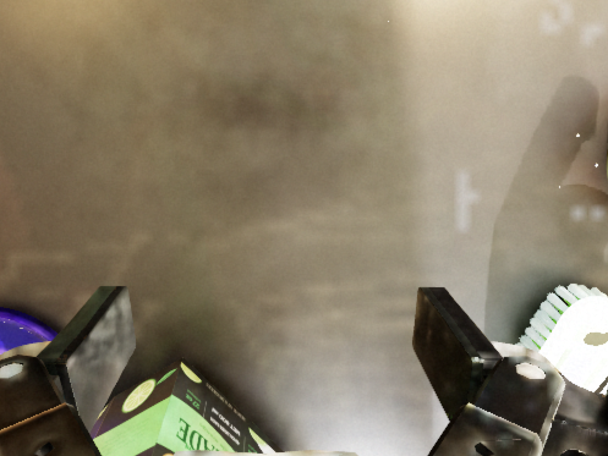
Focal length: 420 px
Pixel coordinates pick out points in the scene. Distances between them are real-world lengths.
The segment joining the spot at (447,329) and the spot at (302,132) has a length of 0.137 m.
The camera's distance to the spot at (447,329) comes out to 0.103 m.
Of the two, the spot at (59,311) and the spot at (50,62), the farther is the spot at (59,311).
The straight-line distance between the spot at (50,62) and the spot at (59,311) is 0.136 m.
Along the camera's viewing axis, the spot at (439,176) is 0.225 m out.
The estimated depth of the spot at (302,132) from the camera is 0.213 m.
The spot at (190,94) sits 0.204 m from the camera.
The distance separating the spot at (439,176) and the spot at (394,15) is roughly 0.080 m.
